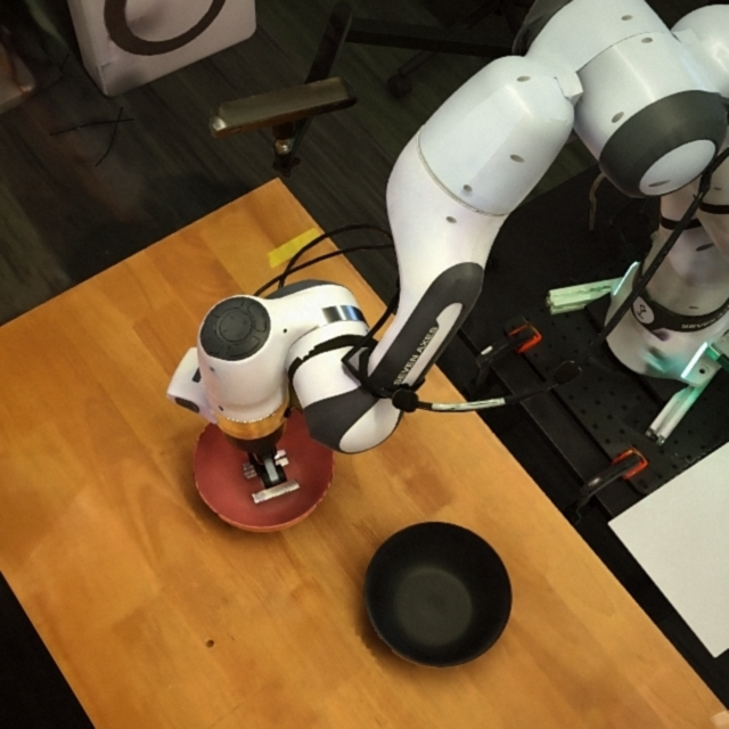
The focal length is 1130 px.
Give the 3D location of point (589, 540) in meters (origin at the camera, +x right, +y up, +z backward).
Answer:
(0.433, -0.339, -2.180)

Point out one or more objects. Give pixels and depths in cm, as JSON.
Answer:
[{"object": "short bar", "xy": [278, 491], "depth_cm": 139.9}, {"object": "black bowl", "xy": [465, 591], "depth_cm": 136.1}]

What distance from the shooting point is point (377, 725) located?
1.287 meters

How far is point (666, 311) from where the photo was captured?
1.392 metres

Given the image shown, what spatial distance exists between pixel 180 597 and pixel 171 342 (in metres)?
0.350

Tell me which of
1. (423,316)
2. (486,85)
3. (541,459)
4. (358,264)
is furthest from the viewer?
(358,264)

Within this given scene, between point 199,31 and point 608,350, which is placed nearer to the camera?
point 608,350

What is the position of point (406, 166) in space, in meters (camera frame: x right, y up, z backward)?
(0.037, 0.174, -0.994)

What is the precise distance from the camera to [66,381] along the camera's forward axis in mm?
1477

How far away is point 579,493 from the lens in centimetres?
222.5

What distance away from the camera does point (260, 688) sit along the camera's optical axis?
130.1 cm

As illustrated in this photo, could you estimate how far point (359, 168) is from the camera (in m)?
2.582

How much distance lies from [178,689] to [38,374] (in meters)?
0.457

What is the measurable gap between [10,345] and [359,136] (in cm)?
131.7

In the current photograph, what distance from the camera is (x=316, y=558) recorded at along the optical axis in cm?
137.7

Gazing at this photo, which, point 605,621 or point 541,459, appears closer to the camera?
point 605,621

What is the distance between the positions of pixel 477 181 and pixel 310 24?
1.969 metres

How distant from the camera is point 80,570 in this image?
1.358 meters
